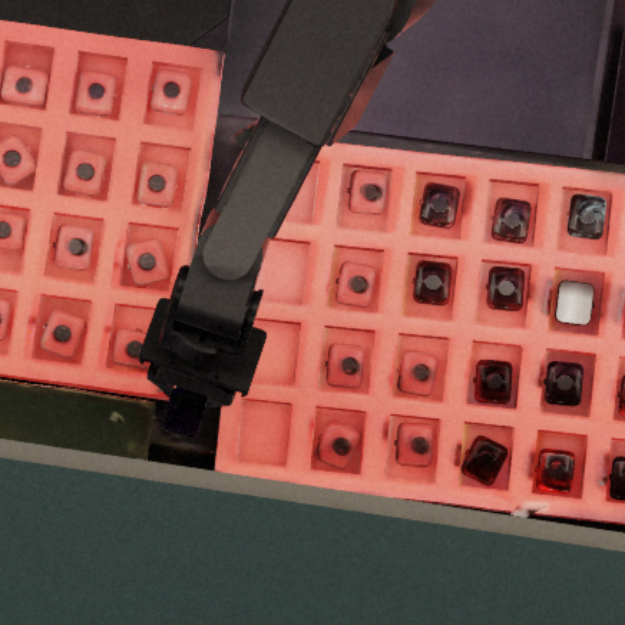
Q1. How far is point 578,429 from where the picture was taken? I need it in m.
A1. about 2.84 meters

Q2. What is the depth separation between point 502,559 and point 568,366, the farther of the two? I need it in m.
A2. about 0.46 meters

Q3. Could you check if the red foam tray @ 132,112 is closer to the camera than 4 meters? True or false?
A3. true

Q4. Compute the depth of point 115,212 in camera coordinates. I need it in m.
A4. about 2.82 meters

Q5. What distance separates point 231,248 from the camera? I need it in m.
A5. about 2.55 meters

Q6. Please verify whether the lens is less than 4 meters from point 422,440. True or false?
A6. true

